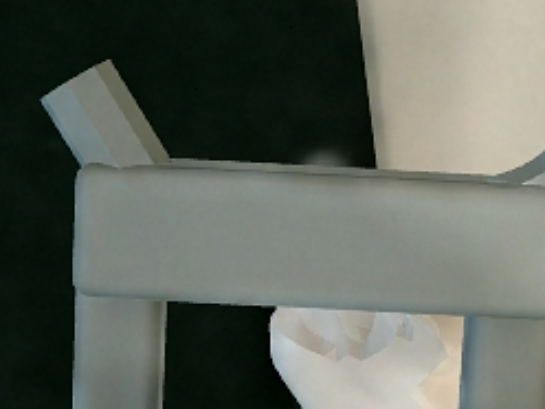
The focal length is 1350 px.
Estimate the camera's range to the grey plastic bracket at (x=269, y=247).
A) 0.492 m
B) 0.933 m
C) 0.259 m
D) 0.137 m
D
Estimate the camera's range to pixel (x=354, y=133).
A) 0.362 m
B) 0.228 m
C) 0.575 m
B
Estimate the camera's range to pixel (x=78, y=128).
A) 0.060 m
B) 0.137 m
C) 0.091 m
B
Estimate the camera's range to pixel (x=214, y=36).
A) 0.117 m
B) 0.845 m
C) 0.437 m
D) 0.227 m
D
